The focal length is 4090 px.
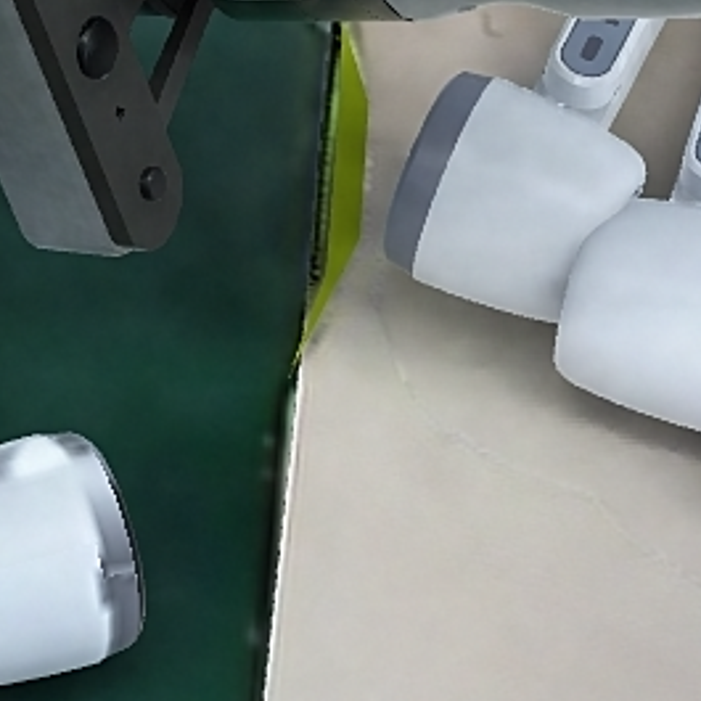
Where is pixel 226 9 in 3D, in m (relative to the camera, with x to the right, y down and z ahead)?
(-0.030, -0.082, 0.986)

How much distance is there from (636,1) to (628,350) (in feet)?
0.58

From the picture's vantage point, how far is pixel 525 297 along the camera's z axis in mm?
1122

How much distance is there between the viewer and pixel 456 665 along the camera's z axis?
108.0cm

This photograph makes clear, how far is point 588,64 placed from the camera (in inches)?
45.39

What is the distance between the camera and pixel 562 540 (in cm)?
111.0

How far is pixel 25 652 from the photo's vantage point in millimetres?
1026

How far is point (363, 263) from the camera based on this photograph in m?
1.16

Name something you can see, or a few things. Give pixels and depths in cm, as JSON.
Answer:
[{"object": "dryer", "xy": [659, 339], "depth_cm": 109.8}]

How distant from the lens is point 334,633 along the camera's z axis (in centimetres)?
108.0

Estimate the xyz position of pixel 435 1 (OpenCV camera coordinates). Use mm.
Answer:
(20, -82, 967)

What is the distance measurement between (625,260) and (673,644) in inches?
4.09

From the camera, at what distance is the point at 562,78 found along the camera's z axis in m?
1.15

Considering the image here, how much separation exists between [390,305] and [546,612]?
10.7cm
